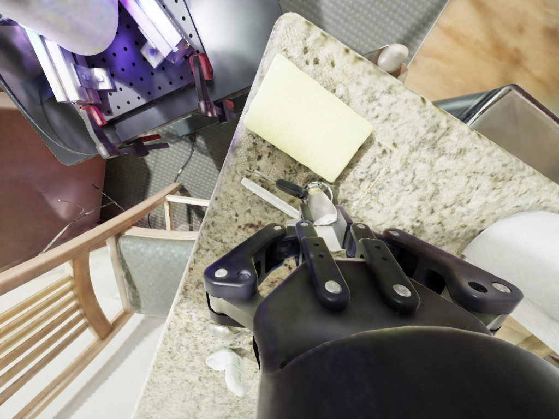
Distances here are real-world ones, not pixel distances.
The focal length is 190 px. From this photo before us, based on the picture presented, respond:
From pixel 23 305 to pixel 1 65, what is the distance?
57.4 centimetres

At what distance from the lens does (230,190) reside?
232 millimetres

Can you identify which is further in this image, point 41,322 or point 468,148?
point 41,322

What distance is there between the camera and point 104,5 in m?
0.27

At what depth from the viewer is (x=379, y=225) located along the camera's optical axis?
24.8 centimetres

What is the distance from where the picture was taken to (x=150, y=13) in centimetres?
29.8

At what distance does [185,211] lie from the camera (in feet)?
4.30

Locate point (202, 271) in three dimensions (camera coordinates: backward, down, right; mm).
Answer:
(-284, 95, -117)

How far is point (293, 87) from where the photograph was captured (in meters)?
0.17

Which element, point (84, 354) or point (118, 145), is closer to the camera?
point (118, 145)

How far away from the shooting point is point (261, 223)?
0.25 m

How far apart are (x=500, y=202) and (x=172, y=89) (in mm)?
565

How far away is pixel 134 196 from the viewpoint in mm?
1274

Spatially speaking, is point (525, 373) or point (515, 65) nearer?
point (525, 373)

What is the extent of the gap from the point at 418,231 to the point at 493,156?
0.369ft

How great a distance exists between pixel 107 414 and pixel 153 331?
0.29m

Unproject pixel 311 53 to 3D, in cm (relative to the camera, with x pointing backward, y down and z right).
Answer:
(-17.8, -14.9, 3.0)
